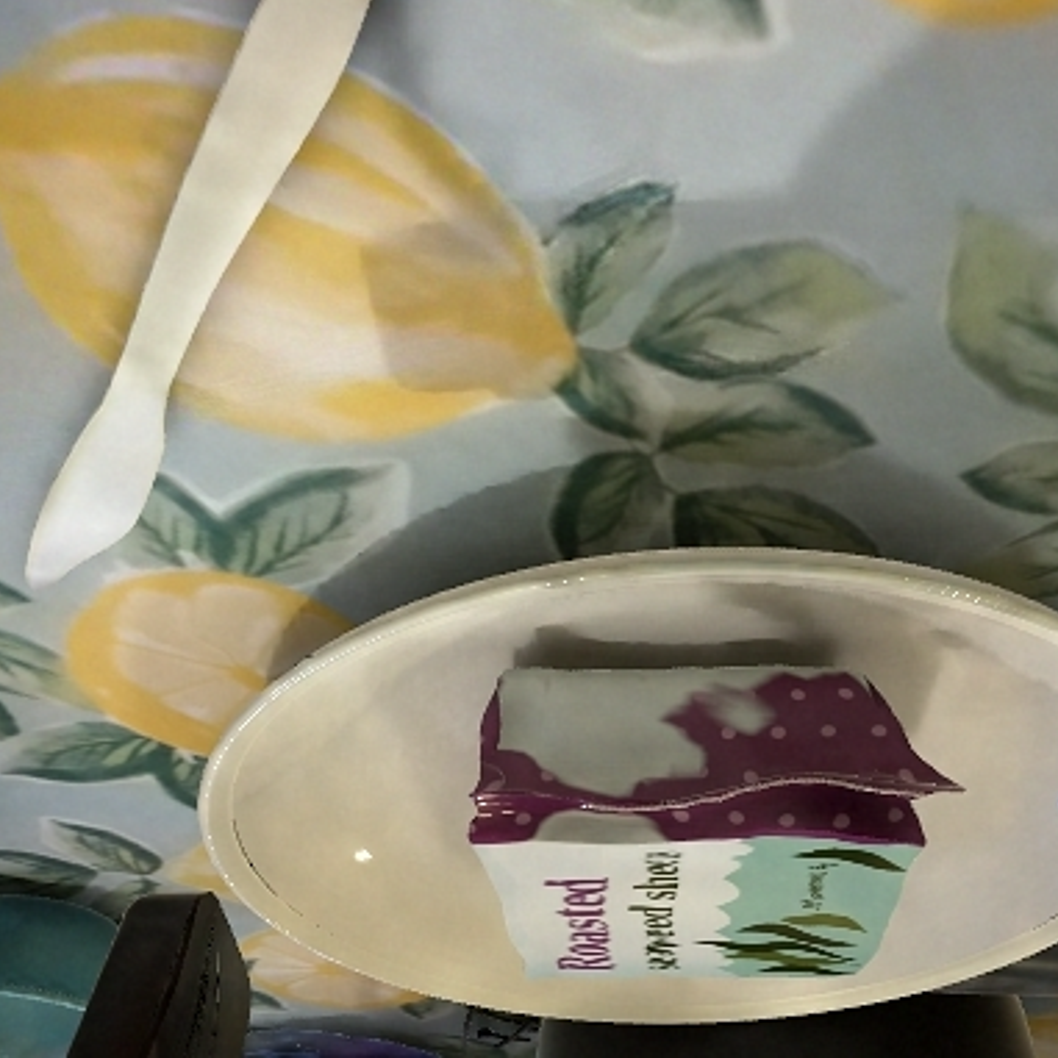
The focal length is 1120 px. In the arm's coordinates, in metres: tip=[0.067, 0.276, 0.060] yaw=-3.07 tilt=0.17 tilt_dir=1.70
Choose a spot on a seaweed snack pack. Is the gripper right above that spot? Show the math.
Seaweed snack pack: pixel (715, 790)
Spot straight below the gripper: (641, 325)
Offset right in the image ≈ 0.014 m
Offset up in the image ≈ -0.074 m
Image right, in the arm's axes = (cos(yaw), sin(yaw)) = (cos(-3.07), sin(-3.07)) = (-0.997, -0.072)
Image up, in the arm's axes = (-sin(yaw), cos(yaw)) = (0.072, -0.997)
Move = offset right × image right + offset up × image up = 0.014 × (-0.997, -0.072) + (-0.074) × (0.072, -0.997) = (-0.019, 0.073) m
Goal = tip + move = (0.067, 0.276) + (-0.019, 0.073) = (0.048, 0.349) m
Length of the move = √((-0.019)² + 0.073²) = 0.075 m
Lined up (within 0.02 m)? 0.075 ≥ 0.02, so no
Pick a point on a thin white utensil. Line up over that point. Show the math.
Thin white utensil: pixel (126, 420)
Spot straight below the gripper: (641, 325)
Offset right in the image ≈ -0.086 m
Offset up in the image ≈ -0.017 m
Image right, in the arm's axes = (cos(yaw), sin(yaw)) = (cos(-3.07), sin(-3.07)) = (-0.997, -0.072)
Image up, in the arm's axes = (-sin(yaw), cos(yaw)) = (0.072, -0.997)
Move = offset right × image right + offset up × image up = -0.086 × (-0.997, -0.072) + (-0.017) × (0.072, -0.997) = (0.085, 0.023) m
Goal = tip + move = (0.067, 0.276) + (0.085, 0.023) = (0.152, 0.299) m
Length of the move = √(0.085² + 0.023²) = 0.088 m
Lined up already (within 0.02 m)? 0.088 ≥ 0.02, so no
